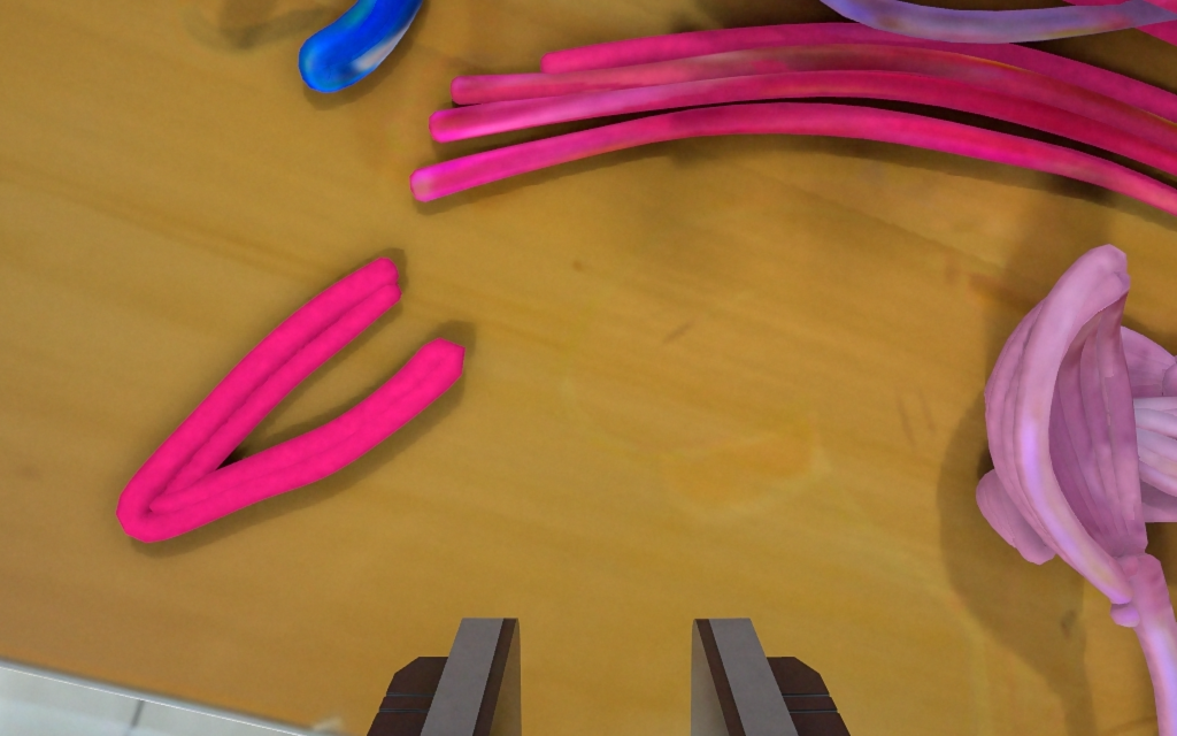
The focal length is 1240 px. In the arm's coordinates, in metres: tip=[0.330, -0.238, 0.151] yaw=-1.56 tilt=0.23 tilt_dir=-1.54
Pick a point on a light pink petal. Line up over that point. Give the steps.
Light pink petal: at (1059, 361)
Spot straight below the gripper: (482, 489)
Error right in the picture: about 0.101 m
Error up in the picture: about 0.029 m
Picture right, in the arm's axes = (cos(yaw), sin(yaw)) = (cos(-1.56), sin(-1.56)) = (0.011, -1.000)
Picture up, in the arm's axes = (-sin(yaw), cos(yaw)) = (1.000, 0.011)
Move = error right * picture right + error up * picture up = 0.101 * (0.011, -1.000) + 0.029 * (1.000, 0.011) = (0.030, -0.101) m
Goal = tip + move = (0.330, -0.238) + (0.030, -0.101) = (0.360, -0.339) m
Length of the move = sqrt(0.030^2 + (-0.101)^2) = 0.105 m
Lined up before the move (within 0.02 m)? 0.105 >= 0.02, so no
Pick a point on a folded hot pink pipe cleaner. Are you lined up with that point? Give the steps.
Folded hot pink pipe cleaner: at (176, 477)
Spot straight below the gripper: (482, 489)
Error right in the picture: about -0.059 m
Error up in the picture: about 0.008 m
Picture right, in the arm's axes = (cos(yaw), sin(yaw)) = (cos(-1.56), sin(-1.56)) = (0.011, -1.000)
Picture up, in the arm's axes = (-sin(yaw), cos(yaw)) = (1.000, 0.011)
Move = error right * picture right + error up * picture up = -0.059 * (0.011, -1.000) + 0.008 * (1.000, 0.011) = (0.007, 0.059) m
Goal = tip + move = (0.330, -0.238) + (0.007, 0.059) = (0.337, -0.179) m
Length of the move = sqrt(0.007^2 + 0.059^2) = 0.059 m
Lined up (within 0.02 m)? 0.059 >= 0.02, so no
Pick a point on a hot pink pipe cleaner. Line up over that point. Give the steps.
Hot pink pipe cleaner: at (672, 125)
Spot straight below the gripper: (482, 489)
Error right in the picture: about 0.038 m
Error up in the picture: about 0.073 m
Picture right, in the arm's axes = (cos(yaw), sin(yaw)) = (cos(-1.56), sin(-1.56)) = (0.011, -1.000)
Picture up, in the arm's axes = (-sin(yaw), cos(yaw)) = (1.000, 0.011)
Move = error right * picture right + error up * picture up = 0.038 * (0.011, -1.000) + 0.073 * (1.000, 0.011) = (0.073, -0.037) m
Goal = tip + move = (0.330, -0.238) + (0.073, -0.037) = (0.403, -0.275) m
Length of the move = sqrt(0.073^2 + (-0.037)^2) = 0.082 m
Lined up before the move (within 0.02 m)? 0.082 >= 0.02, so no
